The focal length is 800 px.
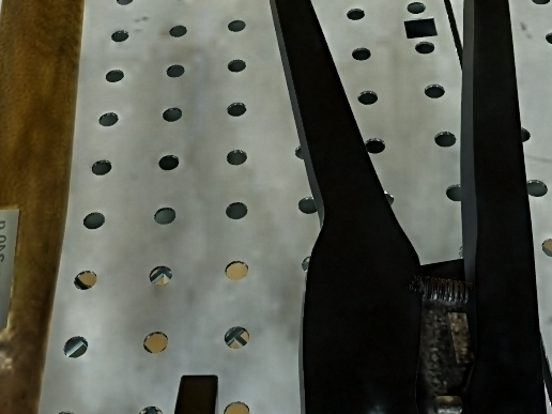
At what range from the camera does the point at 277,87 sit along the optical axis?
31.5 centimetres

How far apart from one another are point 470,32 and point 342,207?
8.4cm

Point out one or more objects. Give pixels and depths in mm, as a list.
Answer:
- hammer (1, 275): 202 mm

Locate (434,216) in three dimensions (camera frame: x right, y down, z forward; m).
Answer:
(0.053, 0.003, 0.268)

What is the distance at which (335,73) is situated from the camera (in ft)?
0.774

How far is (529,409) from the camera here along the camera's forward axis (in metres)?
0.179

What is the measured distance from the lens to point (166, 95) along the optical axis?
31.7 cm

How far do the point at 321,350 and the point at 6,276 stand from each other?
0.271 ft

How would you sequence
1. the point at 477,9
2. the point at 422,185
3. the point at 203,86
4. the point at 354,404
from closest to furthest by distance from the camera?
the point at 354,404
the point at 477,9
the point at 422,185
the point at 203,86

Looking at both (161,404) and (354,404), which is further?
(161,404)

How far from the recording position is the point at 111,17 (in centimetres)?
35.1

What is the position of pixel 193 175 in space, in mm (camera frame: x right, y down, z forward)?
(-30, -11, 289)

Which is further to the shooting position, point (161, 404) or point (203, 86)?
point (203, 86)

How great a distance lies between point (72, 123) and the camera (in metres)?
0.235

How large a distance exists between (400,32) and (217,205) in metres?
0.112

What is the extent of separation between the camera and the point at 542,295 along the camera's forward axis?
24.6cm

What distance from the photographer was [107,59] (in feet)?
1.094

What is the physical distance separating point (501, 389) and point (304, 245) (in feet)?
0.322
